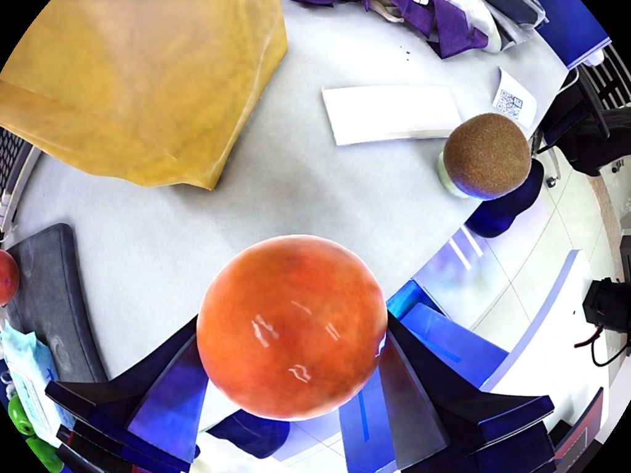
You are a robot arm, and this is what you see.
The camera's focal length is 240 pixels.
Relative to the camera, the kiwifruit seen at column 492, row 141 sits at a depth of 115 mm.
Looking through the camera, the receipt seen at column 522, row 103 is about 174 mm away.
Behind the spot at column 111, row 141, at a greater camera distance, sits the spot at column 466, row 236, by 853 mm.
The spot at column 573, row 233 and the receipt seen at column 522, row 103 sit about 1617 mm from each other.
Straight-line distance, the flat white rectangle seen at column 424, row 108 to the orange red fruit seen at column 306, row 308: 200 mm.
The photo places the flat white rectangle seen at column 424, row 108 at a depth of 179 mm.
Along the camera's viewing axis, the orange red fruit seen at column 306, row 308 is 63 mm out.
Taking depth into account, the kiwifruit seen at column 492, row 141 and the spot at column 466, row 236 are 985 mm apart.
